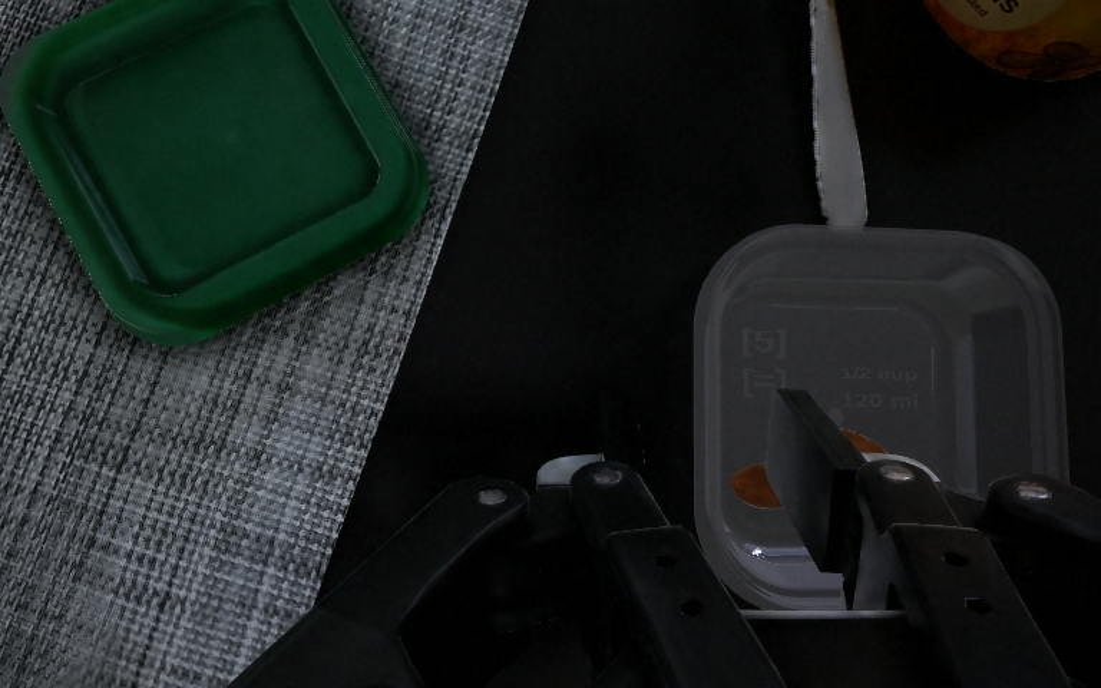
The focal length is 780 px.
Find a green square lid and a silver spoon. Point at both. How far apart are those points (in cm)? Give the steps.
Green square lid: pixel (187, 144), depth ≈ 20.2 cm
Silver spoon: pixel (845, 165), depth ≈ 22.0 cm
Gap in the image plane ≈ 17.8 cm
Depth gap = 22.0 − 20.2 = 1.8 cm
Straight-line distance = √(gap in the image plane² + depth gap²) = √(17.8² + 1.8²) = 17.9 cm
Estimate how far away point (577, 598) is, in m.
0.124
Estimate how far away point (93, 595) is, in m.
0.191
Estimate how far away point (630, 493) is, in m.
0.119
